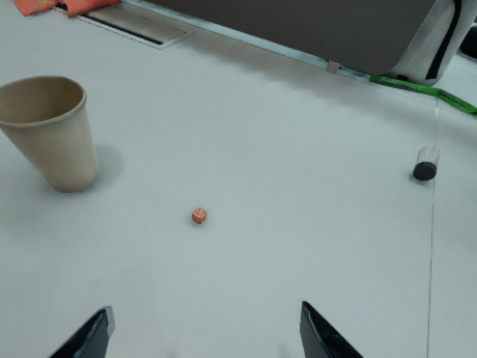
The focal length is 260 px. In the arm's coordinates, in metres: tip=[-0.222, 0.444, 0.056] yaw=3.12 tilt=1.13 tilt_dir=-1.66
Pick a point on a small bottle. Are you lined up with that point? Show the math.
Small bottle: pixel (430, 156)
Where the gripper would land if lowered vertically: (198, 353)
Gap right in the picture ≈ 0.298 m
Gap up in the picture ≈ 0.211 m
Picture right, in the arm's axes = (cos(yaw), sin(yaw)) = (cos(3.12), sin(3.12)) = (-1.000, 0.022)
Picture up, in the arm's axes = (-sin(yaw), cos(yaw)) = (-0.022, -1.000)
Move = gap right × picture right + gap up × picture up = 0.298 × (-1.000, 0.022) + 0.211 × (-0.022, -1.000) = (-0.303, -0.204) m
New position = tip + move = (-0.222, 0.444) + (-0.303, -0.204) = (-0.525, 0.240) m
Length of the move = √((-0.303)² + (-0.204)²) = 0.365 m
Lined up (within 0.02 m)? 0.365 ≥ 0.02, so no
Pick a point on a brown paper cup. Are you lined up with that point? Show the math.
Brown paper cup: pixel (73, 163)
Where the gripper would land if lowered vertically: (198, 353)
Gap right in the picture ≈ -0.121 m
Gap up in the picture ≈ 0.153 m
Picture right, in the arm's axes = (cos(yaw), sin(yaw)) = (cos(3.12), sin(3.12)) = (-1.000, 0.022)
Picture up, in the arm's axes = (-sin(yaw), cos(yaw)) = (-0.022, -1.000)
Move = gap right × picture right + gap up × picture up = -0.121 × (-1.000, 0.022) + 0.153 × (-0.022, -1.000) = (0.118, -0.156) m
New position = tip + move = (-0.222, 0.444) + (0.118, -0.156) = (-0.104, 0.288) m
Length of the move = √(0.118² + (-0.156)²) = 0.196 m
Lined up (within 0.02 m)? 0.196 ≥ 0.02, so no
